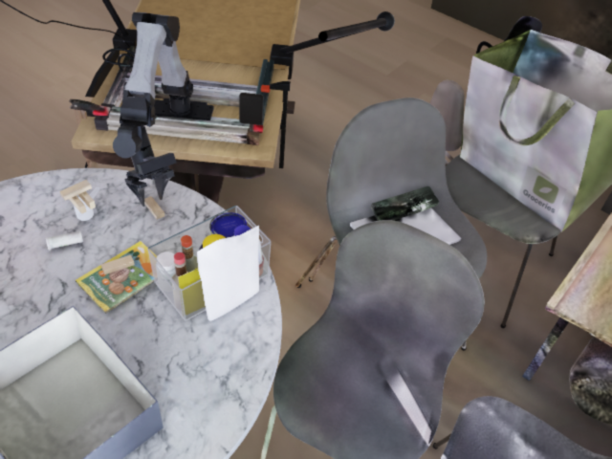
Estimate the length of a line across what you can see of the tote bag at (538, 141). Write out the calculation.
Real span ≈ 57.9 cm
Edges: (532, 210), (548, 35)
Span in pixels = √((548 − 532)² + (210 − 35)²) = 176 px
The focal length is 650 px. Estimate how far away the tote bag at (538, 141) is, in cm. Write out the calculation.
Depth = focal length × real span ÷ span in pixels = 650 × 57.9 ÷ 176 = 213.8 cm
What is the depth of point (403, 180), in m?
2.270
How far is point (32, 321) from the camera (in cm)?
151.0
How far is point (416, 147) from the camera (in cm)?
220.4
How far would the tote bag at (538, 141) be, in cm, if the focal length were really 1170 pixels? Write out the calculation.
Depth = focal length × real span ÷ span in pixels = 1170 × 57.9 ÷ 176 = 384.9 cm
